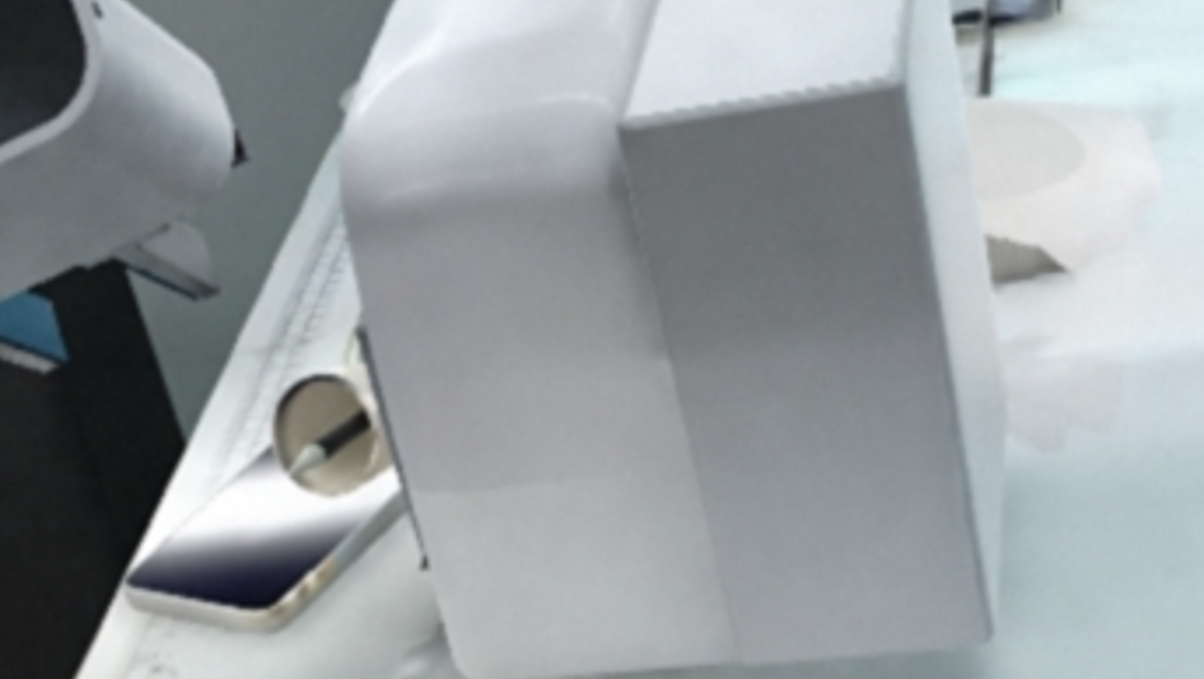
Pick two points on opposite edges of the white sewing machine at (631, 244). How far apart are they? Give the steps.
Actual size ≈ 19.2 cm
Endpoints: (350, 256), (983, 230)
Size in pixels = √((983 − 350)² + (256 − 230)²) = 634 px
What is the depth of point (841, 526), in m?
0.779
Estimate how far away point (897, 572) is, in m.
0.784
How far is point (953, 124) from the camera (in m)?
0.804
